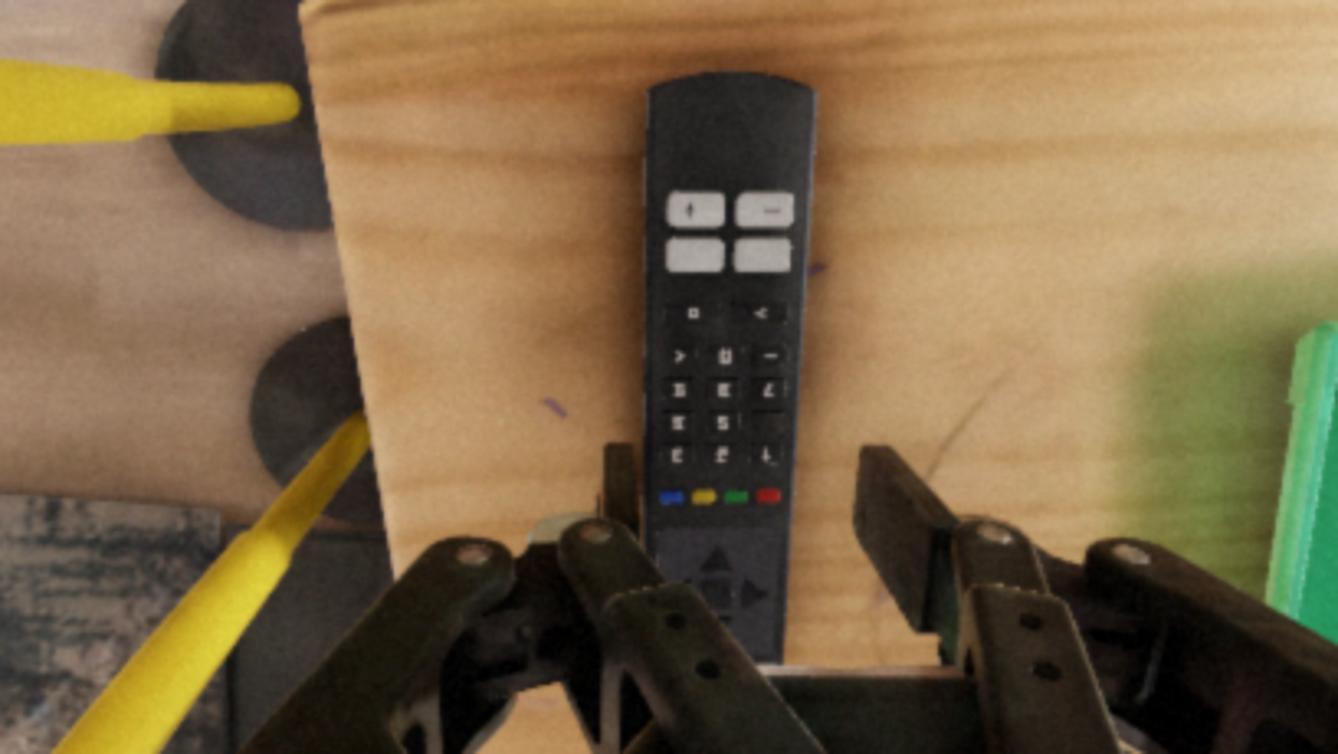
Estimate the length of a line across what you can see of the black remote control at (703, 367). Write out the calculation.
Actual size: about 3.6 cm
Opposite edges: (642, 366), (799, 369)
Size in pixels = sqrt((799 - 642)^2 + (369 - 366)^2) = 157 px
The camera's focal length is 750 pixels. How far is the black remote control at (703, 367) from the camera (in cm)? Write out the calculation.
Distance = focal length * actual size / size in pixels = 750 * 3.6 / 157 = 17.2 cm
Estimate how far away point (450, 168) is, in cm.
17.5
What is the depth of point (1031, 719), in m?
0.077
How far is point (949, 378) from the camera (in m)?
0.193
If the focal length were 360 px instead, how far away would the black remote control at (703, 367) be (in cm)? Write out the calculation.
Distance = focal length * actual size / size in pixels = 360 * 3.6 / 157 = 8.3 cm
